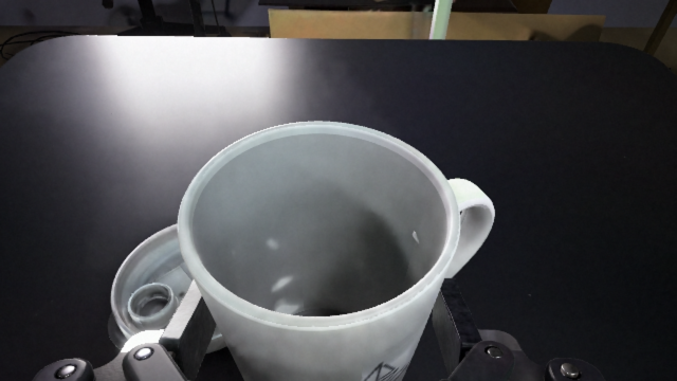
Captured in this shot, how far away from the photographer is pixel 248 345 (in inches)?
4.76

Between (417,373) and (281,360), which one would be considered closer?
(281,360)

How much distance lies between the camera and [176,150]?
34.9 cm

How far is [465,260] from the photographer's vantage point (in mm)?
197

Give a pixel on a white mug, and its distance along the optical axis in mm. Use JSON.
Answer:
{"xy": [306, 294], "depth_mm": 228}

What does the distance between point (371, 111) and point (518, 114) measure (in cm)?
13.1

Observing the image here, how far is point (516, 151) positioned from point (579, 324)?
0.152 m

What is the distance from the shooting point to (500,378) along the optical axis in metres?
0.116

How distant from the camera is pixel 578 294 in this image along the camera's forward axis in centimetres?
25.6

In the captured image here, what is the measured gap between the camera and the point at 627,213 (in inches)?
11.96

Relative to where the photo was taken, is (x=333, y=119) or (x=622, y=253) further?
(x=333, y=119)

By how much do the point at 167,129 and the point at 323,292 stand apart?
223mm

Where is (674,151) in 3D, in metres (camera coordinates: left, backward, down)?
(-0.272, -0.354, -0.031)

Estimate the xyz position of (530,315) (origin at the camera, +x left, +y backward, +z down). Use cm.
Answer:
(-10.8, -24.6, 7.1)

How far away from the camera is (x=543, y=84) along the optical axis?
42.8 cm

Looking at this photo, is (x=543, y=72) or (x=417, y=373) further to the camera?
(x=543, y=72)

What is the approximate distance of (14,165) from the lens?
33.5 centimetres

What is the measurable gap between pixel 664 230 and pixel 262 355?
296 millimetres
